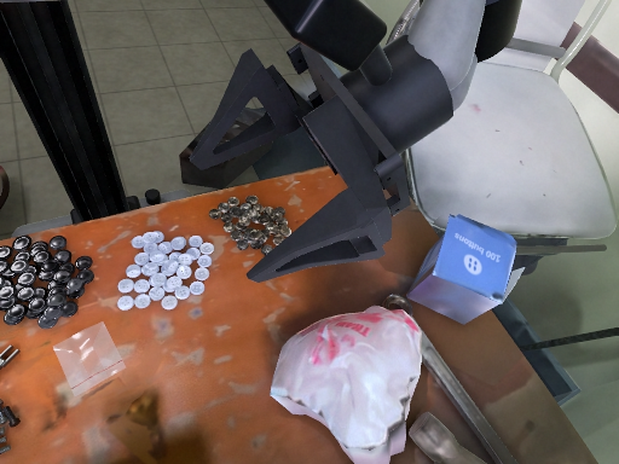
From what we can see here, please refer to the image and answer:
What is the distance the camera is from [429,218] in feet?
2.172

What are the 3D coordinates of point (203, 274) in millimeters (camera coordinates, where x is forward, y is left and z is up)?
(403, 108, -44)

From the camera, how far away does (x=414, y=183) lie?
2.258ft

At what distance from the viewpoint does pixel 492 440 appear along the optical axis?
36.1 cm

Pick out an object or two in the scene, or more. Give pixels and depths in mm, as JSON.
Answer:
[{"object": "small clear zip bag", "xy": [93, 360], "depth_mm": 335}, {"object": "blue cardboard box", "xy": [466, 261], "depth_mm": 382}, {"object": "steel wrench", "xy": [439, 364], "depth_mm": 391}]

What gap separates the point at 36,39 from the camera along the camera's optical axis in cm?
52.4

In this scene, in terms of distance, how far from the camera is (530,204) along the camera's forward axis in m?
0.687

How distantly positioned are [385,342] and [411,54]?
0.731ft

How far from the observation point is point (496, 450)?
14.05 inches

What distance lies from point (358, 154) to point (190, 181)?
51.62 inches

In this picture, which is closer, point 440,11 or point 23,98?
point 440,11

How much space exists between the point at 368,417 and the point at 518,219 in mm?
517

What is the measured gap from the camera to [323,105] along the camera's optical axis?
8.11 inches

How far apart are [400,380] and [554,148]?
64.2 centimetres

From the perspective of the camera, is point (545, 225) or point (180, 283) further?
point (545, 225)

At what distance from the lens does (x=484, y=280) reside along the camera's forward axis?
0.378 m

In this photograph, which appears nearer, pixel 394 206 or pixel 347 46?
pixel 347 46

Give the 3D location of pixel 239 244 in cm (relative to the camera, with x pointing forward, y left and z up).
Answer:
(43.2, 7.6, -1.4)
